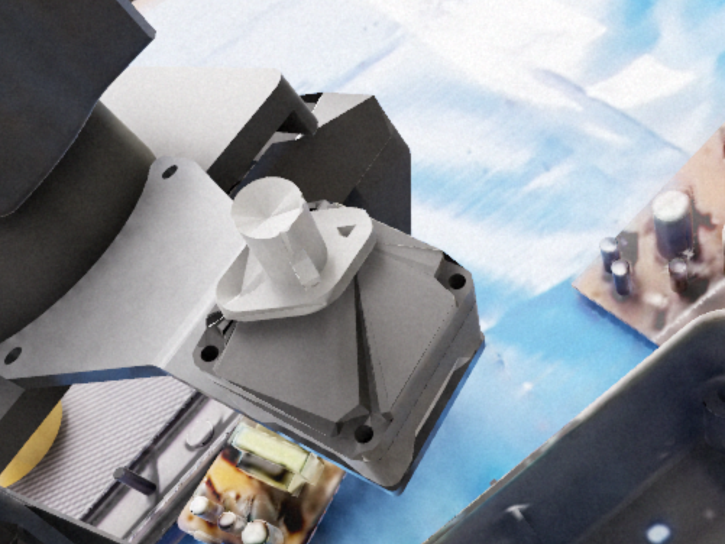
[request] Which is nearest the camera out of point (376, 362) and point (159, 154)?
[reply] point (376, 362)
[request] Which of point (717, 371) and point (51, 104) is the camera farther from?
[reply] point (717, 371)
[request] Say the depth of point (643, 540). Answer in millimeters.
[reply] 170
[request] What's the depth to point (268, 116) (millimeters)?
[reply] 158
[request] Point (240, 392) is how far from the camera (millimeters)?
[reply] 94
